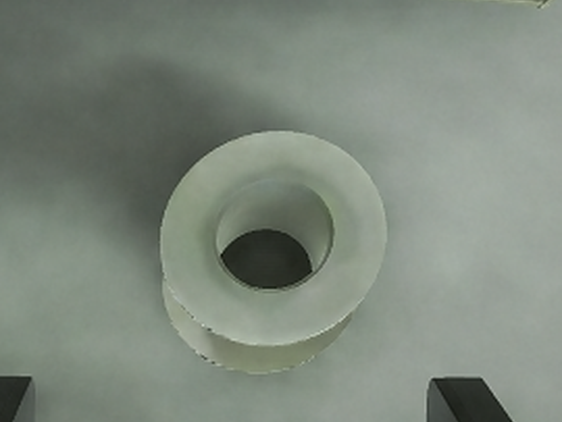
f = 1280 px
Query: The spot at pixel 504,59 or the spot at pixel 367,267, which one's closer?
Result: the spot at pixel 367,267
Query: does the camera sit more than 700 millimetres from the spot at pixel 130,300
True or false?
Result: false
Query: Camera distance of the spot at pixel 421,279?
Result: 279 millimetres
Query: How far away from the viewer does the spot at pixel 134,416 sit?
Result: 265 millimetres
